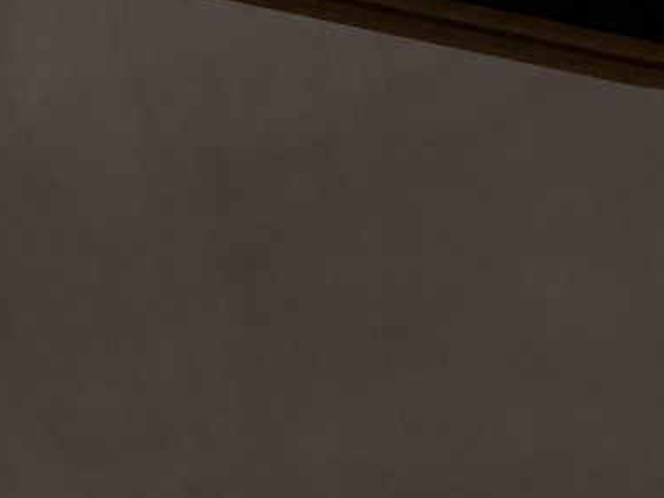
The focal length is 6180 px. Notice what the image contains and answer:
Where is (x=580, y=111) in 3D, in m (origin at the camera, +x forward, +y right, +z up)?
(0.430, 0.017, 0.010)

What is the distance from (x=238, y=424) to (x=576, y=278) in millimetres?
28

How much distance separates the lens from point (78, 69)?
435mm

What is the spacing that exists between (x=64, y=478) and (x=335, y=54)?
41 mm

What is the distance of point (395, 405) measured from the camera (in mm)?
443

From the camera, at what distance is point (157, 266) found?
17.35 inches

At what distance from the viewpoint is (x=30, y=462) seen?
0.450 m

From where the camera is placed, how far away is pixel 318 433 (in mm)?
445

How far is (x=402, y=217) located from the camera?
0.436 m

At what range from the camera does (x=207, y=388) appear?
17.51 inches

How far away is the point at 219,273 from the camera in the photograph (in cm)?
44.0

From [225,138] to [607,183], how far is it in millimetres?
27

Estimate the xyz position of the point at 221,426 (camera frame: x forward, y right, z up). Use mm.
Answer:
(446, -8, -13)

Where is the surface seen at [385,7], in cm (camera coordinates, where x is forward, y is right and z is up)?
(43.3, 0.4, 1.7)

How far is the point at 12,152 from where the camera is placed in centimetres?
43.9
